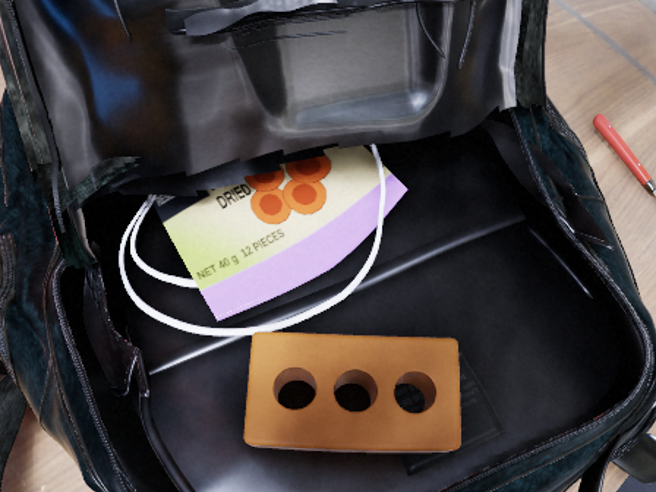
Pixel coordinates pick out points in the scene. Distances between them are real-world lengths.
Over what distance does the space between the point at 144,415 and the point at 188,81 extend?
0.535 ft

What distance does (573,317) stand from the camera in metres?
0.26

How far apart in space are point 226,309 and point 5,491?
21.5 cm

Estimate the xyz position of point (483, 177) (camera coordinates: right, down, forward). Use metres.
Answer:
(0.108, -0.048, 0.316)

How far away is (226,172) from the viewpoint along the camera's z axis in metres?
0.26

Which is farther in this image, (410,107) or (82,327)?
(82,327)

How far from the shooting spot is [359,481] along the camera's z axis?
20.7 cm

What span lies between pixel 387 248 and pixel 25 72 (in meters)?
0.22

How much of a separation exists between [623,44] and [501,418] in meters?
0.60

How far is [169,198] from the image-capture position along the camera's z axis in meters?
0.28

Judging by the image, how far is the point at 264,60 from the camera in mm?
197

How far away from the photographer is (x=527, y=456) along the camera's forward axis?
195mm

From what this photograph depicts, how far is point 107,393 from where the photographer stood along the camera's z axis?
245 millimetres

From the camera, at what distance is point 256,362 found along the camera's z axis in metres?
0.21

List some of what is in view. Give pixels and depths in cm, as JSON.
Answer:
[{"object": "white cable", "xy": [163, 277], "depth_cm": 25.7}, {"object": "orange brick block", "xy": [371, 371], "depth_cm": 21.4}]

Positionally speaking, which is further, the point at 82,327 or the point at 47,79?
the point at 82,327

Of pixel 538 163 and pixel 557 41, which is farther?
pixel 557 41

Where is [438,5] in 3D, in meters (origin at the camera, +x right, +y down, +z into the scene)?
(0.051, -0.112, 0.198)
